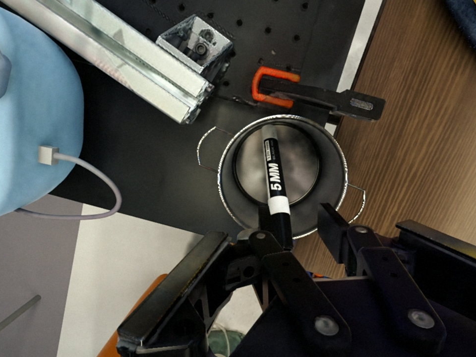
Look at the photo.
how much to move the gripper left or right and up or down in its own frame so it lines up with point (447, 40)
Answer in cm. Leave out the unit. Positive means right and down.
(17.4, -12.9)
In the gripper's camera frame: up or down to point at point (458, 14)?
up
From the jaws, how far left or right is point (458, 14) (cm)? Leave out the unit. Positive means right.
17.0
